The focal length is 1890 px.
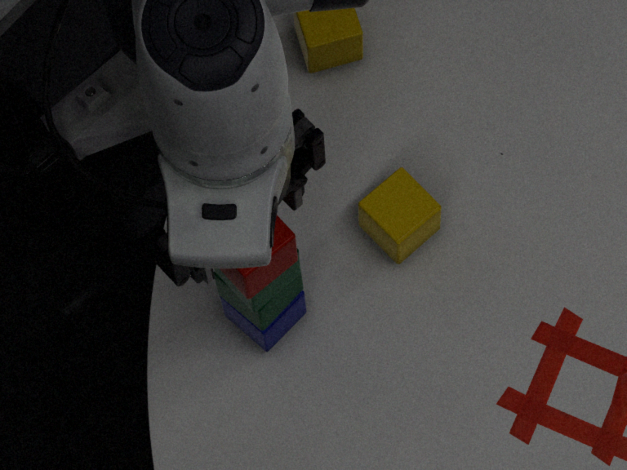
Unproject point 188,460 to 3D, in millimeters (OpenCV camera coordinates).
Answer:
(-100, 182, 1525)

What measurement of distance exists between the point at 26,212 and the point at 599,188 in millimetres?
887

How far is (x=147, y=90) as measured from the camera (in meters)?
1.088

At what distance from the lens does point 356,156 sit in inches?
63.82

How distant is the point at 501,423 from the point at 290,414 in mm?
171

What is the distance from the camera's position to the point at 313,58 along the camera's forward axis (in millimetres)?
1624

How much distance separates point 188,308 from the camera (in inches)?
61.96

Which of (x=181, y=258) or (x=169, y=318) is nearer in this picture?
(x=181, y=258)

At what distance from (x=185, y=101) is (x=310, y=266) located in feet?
1.745

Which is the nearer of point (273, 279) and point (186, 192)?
point (186, 192)

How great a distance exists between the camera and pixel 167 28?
3.484ft

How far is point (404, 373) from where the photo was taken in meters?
1.547

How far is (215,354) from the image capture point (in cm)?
155.8

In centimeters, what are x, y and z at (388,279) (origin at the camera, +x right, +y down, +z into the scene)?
(6.2, 3.7, 157.8)

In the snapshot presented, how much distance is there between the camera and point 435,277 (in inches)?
62.11

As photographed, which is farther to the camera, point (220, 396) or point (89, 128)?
point (220, 396)

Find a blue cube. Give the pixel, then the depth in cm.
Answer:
[288, 321], 154.3 cm

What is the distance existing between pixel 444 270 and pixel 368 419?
0.144 meters
